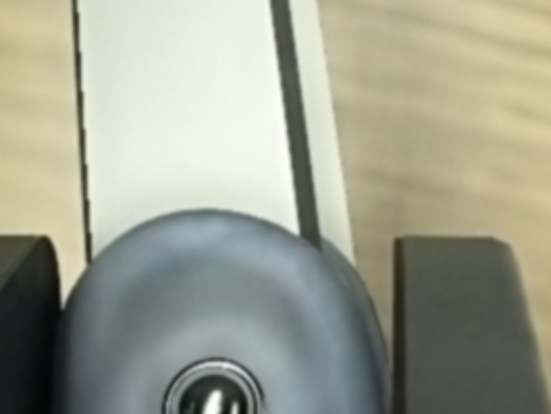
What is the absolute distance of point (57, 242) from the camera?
17.3 centimetres

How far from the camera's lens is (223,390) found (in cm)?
7.9

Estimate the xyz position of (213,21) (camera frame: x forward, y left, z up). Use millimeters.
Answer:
(89, 4, 11)

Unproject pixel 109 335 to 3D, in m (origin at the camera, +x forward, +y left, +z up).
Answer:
(0.081, 0.009, -0.007)

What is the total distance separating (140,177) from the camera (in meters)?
0.087

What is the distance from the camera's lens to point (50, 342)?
83mm

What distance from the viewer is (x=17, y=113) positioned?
0.580 feet

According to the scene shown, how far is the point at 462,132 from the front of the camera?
172 mm

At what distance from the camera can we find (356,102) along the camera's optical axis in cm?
17.4

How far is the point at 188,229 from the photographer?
83mm

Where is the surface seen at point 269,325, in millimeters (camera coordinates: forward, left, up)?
(80, 0, -6)

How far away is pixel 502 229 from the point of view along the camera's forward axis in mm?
169
